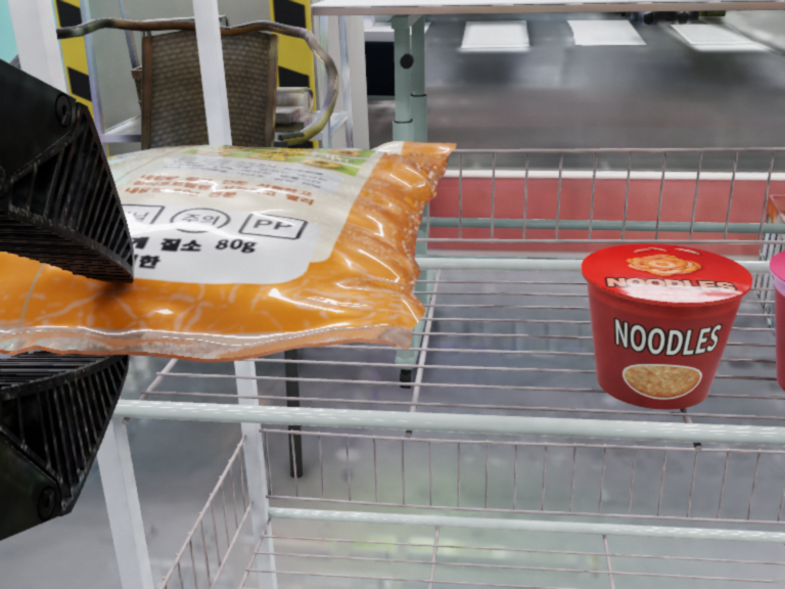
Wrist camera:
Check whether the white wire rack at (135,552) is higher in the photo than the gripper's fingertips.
Nope.
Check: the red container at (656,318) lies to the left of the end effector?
nope
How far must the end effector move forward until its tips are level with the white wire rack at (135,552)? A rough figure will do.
Looks like 12 inches.
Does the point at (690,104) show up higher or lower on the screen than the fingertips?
In the picture, the point at (690,104) appears higher than the fingertips.
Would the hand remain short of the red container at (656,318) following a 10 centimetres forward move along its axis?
yep
